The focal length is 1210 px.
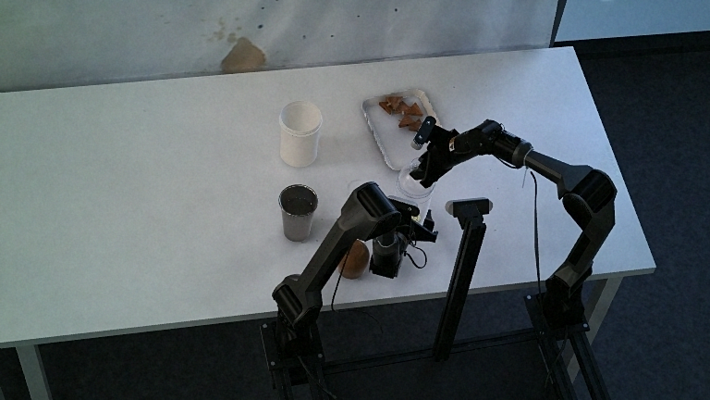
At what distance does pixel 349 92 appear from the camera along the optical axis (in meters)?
3.09

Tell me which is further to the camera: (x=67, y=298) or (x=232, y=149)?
(x=232, y=149)

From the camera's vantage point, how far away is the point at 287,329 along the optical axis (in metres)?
2.53

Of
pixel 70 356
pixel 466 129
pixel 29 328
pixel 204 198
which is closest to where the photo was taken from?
pixel 29 328

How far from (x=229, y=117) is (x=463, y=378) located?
0.89m

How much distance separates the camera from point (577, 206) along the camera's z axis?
93.00 inches

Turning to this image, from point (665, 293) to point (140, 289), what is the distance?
173.1 centimetres

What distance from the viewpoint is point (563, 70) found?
3188mm

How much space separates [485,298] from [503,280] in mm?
838

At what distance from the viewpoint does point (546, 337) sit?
269.0 centimetres

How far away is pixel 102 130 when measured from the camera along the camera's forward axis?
9.688 ft

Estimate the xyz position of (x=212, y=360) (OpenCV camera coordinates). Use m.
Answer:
(-0.405, 0.455, 3.423)

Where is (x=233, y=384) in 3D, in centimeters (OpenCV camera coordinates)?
(-34.1, 51.7, 338.4)

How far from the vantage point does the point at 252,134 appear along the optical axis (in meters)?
2.98

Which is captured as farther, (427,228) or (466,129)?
(466,129)

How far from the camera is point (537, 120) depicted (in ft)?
10.10

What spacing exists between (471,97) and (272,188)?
59.4 centimetres
